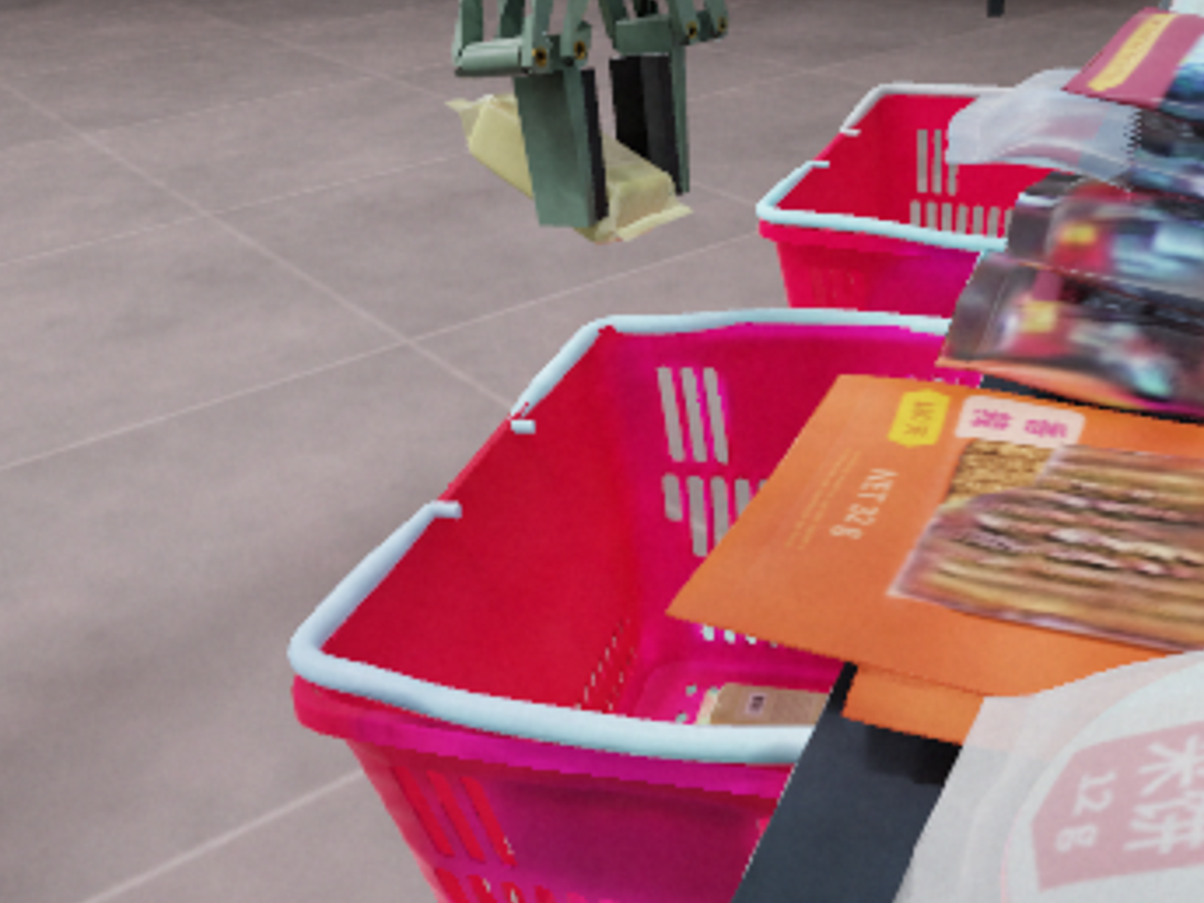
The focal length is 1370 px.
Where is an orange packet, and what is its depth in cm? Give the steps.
Location: (887, 708)
Opposite edges: (850, 690), (972, 721)
Span in pixels = √((972 − 850)² + (721 − 690)²) = 126 px
Physical span ≈ 2.3 cm
Depth = focal length × physical span ÷ span in pixels = 1370 × 2.3 ÷ 126 = 25.0 cm
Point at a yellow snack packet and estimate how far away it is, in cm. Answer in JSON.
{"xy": [631, 176], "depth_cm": 46.5}
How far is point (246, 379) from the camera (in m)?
1.464
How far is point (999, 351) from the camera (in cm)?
37.1
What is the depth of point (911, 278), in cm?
87.4
